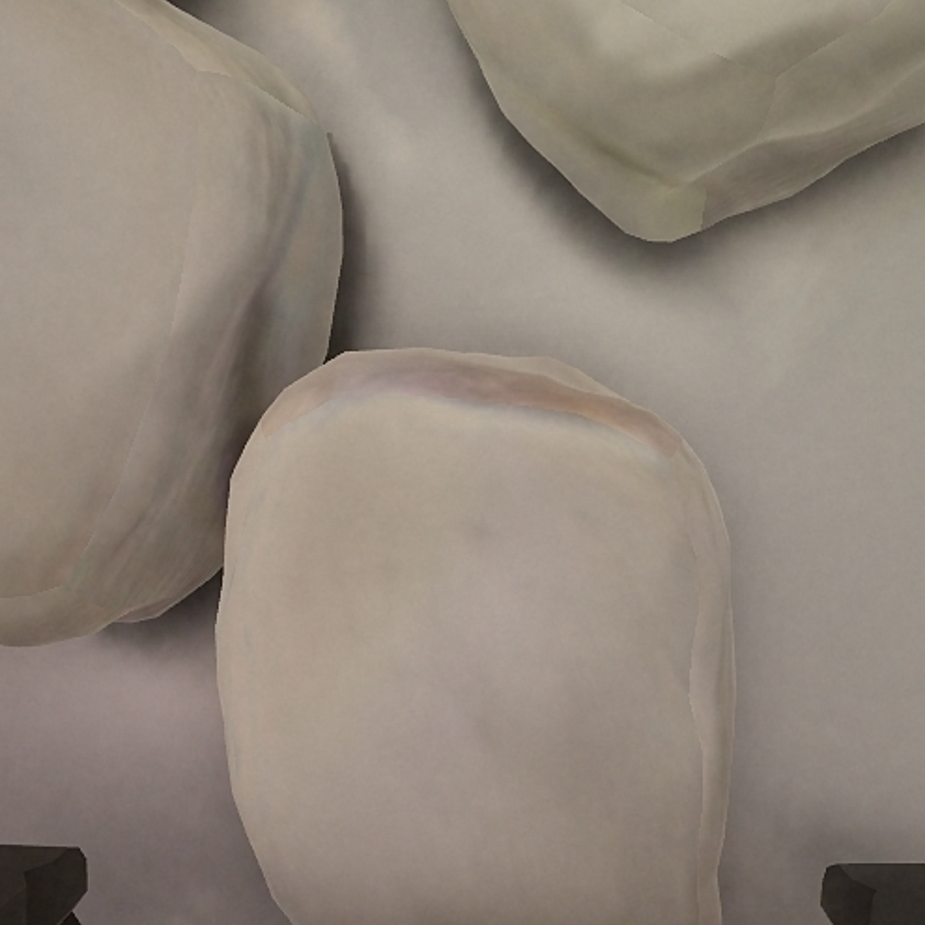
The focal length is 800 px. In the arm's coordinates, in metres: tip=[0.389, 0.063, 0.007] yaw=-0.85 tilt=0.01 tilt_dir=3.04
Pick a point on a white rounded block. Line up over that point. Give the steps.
White rounded block: pixel (563, 591)
Where the gripper would land: (465, 856)
Error right in the picture ≈ 0.011 m
Error up in the picture ≈ 0.033 m
Picture right, in the arm's axes = (cos(yaw), sin(yaw)) = (cos(-0.85), sin(-0.85)) = (0.660, -0.751)
Picture up, in the arm's axes = (-sin(yaw), cos(yaw)) = (0.751, 0.660)
Move = error right × picture right + error up × picture up = 0.011 × (0.660, -0.751) + 0.033 × (0.751, 0.660) = (0.032, 0.014) m
Target = tip + move = (0.389, 0.063) + (0.032, 0.014) = (0.421, 0.077) m
Length of the move = √(0.032² + 0.014²) = 0.035 m
Lined up to begin with (within 0.02 m)? 0.035 ≥ 0.02, so no
